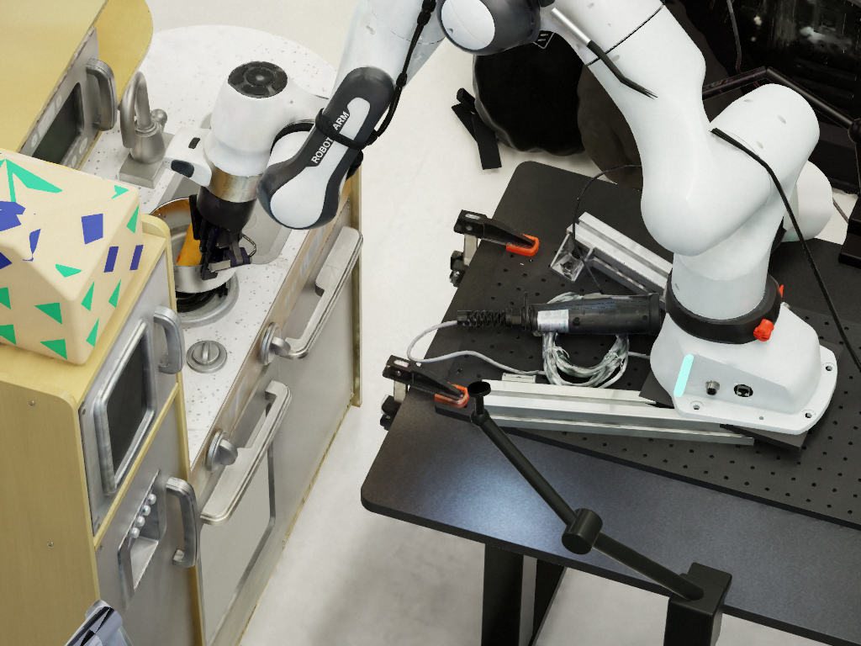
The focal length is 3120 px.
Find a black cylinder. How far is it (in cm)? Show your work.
Position in the image: (629, 309)
Edges: (530, 314), (660, 314)
Apparent size = 660 − 530 = 130 px
Actual size ≈ 15.8 cm
Depth = focal length × actual size / apparent size = 3120 × 15.8 / 130 = 379.2 cm
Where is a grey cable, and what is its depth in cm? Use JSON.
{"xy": [556, 357], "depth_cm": 379.4}
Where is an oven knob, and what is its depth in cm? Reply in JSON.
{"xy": [222, 449], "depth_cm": 397.3}
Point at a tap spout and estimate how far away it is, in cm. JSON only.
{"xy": [139, 98], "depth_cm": 414.5}
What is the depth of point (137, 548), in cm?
384.9
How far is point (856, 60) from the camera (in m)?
4.837
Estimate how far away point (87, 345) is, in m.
3.419
